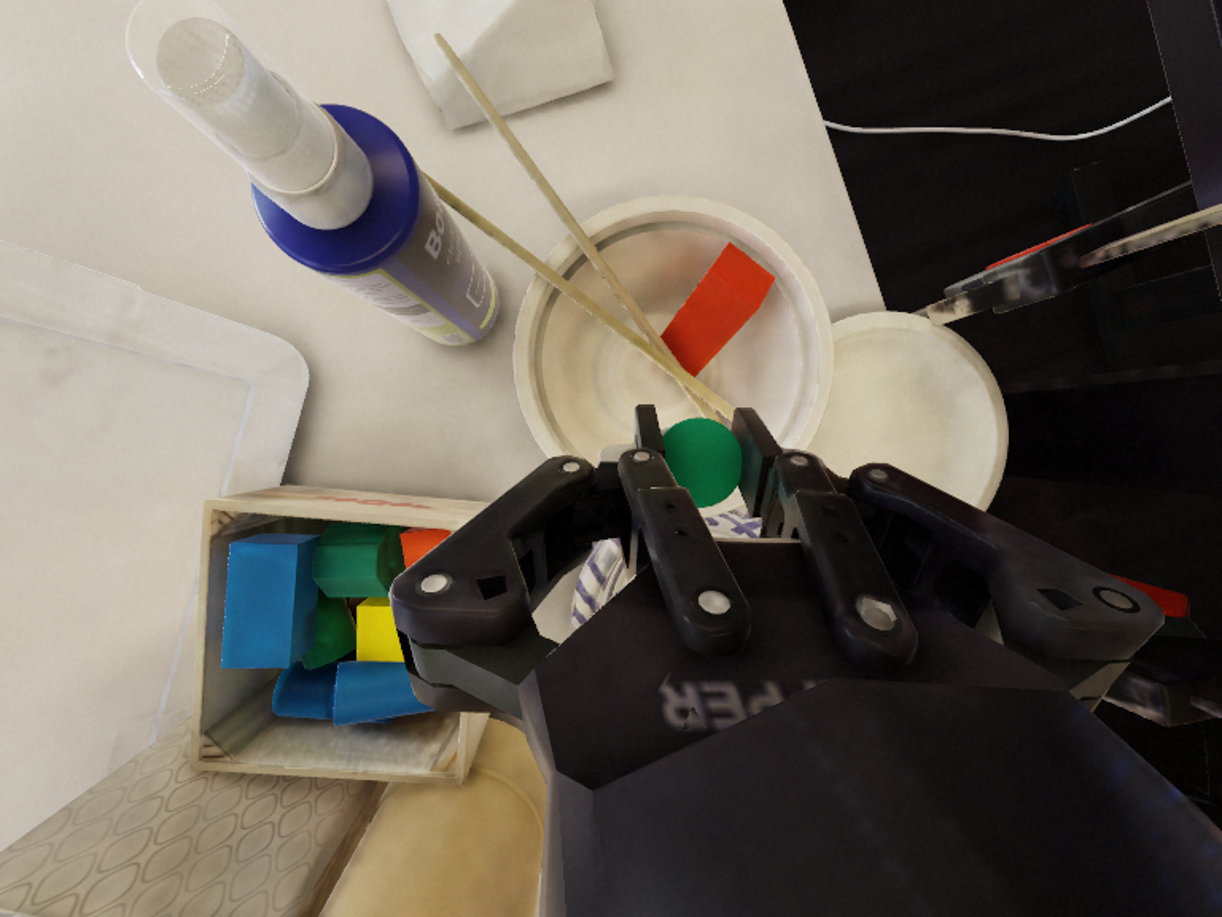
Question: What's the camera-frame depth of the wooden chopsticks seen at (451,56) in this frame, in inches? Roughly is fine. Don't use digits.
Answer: seven inches

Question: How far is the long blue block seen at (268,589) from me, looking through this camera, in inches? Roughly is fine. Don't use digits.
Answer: nine inches

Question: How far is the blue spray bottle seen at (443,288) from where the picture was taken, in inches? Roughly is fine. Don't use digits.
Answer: eight inches

